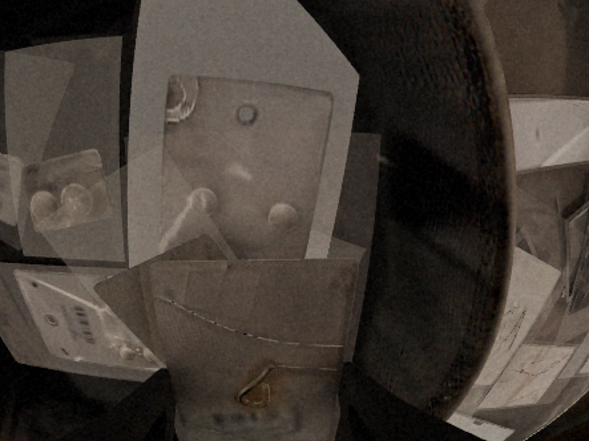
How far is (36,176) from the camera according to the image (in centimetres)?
10.1

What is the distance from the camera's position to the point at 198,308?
0.290ft

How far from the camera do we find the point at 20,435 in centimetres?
11.1

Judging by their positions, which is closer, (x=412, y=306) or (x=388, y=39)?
(x=388, y=39)

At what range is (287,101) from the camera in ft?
0.348

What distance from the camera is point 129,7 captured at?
9.2 centimetres

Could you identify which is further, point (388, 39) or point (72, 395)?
point (72, 395)

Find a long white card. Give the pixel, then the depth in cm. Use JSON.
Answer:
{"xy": [569, 128], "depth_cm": 12.7}

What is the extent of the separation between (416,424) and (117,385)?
152 millimetres

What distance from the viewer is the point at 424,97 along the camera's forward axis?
0.082 meters

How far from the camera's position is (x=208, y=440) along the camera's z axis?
107mm

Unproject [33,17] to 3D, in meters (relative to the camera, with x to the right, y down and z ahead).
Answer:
(-0.097, -0.082, 0.085)

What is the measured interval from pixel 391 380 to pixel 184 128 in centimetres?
12.6

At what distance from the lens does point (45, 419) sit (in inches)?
4.89

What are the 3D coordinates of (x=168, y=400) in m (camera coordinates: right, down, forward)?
(-0.039, 0.057, 0.090)

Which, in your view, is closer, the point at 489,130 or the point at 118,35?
the point at 489,130

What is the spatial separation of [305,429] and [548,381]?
8.78 inches

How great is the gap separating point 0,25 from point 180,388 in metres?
0.156
